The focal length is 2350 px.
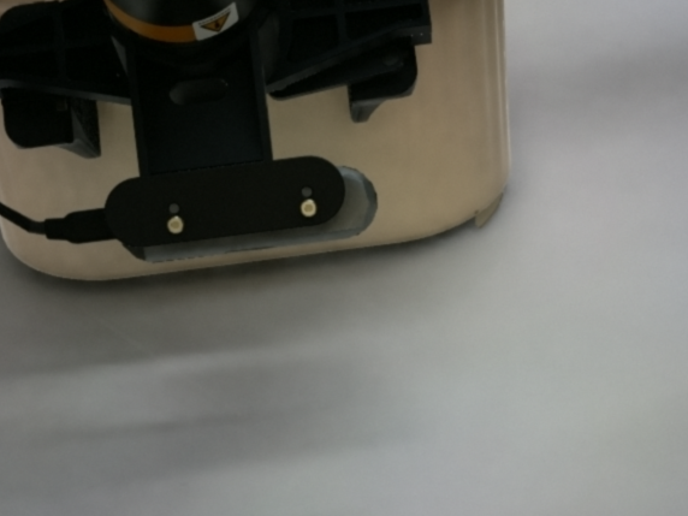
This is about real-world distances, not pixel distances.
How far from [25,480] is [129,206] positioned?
151mm

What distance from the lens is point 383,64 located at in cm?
85.3

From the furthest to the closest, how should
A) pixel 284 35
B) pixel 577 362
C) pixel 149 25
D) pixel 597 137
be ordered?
pixel 597 137, pixel 577 362, pixel 284 35, pixel 149 25

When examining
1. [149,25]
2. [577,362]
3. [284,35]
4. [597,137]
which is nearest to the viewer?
[149,25]

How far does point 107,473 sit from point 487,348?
0.157 m

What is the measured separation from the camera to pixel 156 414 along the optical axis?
916 millimetres

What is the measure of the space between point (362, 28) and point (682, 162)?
8.94 inches

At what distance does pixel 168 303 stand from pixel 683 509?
25.4 cm

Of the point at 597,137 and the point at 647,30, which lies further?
the point at 647,30

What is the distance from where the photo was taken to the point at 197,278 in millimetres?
993

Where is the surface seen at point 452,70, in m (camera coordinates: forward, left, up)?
(0.951, -0.044, 0.076)

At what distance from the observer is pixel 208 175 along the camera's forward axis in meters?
0.789

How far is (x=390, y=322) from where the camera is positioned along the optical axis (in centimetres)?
94.8

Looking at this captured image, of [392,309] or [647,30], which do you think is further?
[647,30]

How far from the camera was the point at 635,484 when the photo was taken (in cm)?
84.5

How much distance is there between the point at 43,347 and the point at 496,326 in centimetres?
18.6

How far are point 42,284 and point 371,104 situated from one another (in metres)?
0.190

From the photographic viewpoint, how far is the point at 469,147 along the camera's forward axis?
0.976 m

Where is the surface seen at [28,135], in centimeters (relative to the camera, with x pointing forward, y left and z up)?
(86.5, 11.6, 4.5)

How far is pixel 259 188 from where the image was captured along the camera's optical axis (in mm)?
789

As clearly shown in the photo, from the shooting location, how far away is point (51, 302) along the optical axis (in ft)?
3.254

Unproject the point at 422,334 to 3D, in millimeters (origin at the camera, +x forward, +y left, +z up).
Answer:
(938, -31, -31)

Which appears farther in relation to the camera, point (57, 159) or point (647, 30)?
point (647, 30)
